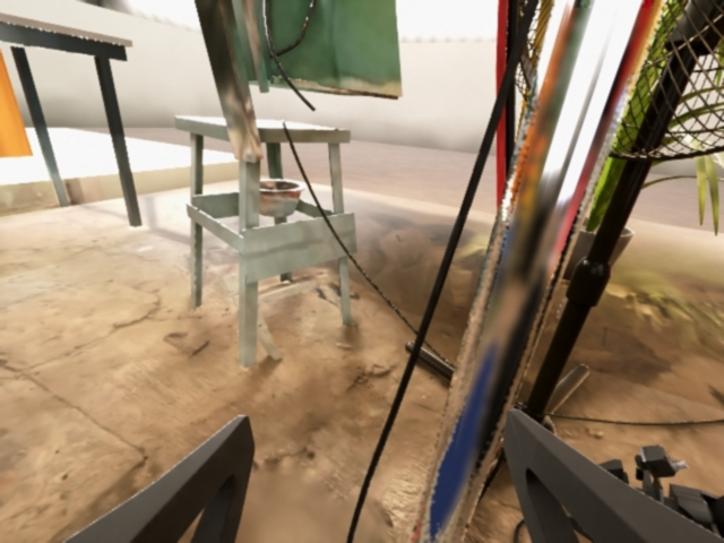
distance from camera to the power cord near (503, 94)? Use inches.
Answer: 7.7 inches.
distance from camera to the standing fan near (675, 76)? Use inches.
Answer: 17.4 inches.
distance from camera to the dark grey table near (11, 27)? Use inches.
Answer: 47.8 inches.
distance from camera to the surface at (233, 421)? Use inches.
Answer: 3.8 inches.
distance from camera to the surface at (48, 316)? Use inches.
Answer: 39.8 inches.
